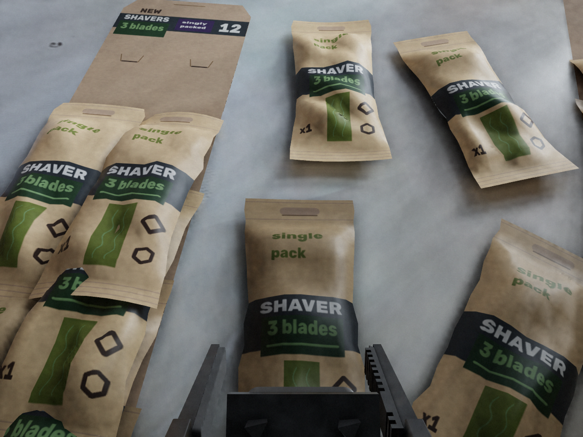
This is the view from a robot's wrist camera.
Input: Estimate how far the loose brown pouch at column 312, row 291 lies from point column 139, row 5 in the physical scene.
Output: 31.6 centimetres
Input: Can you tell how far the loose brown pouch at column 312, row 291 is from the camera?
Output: 22.4 centimetres
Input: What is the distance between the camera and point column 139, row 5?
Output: 38.9 centimetres
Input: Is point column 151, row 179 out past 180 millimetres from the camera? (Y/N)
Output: Y
